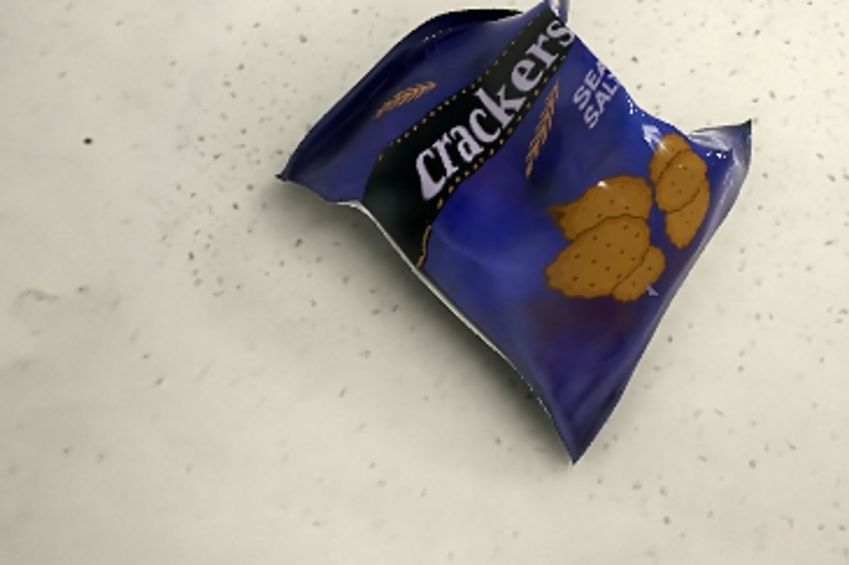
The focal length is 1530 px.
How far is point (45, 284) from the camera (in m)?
0.534
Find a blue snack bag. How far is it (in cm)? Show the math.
Pixel: (564, 242)
Endpoints: (401, 39), (671, 301)
Size in pixels = √((671 − 401)² + (301 − 39)²) = 376 px
Real size ≈ 12.5 cm
Depth = focal length × real size ÷ size in pixels = 1530 × 12.5 ÷ 376 = 50.9 cm
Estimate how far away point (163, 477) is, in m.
0.510
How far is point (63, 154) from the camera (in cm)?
55.1
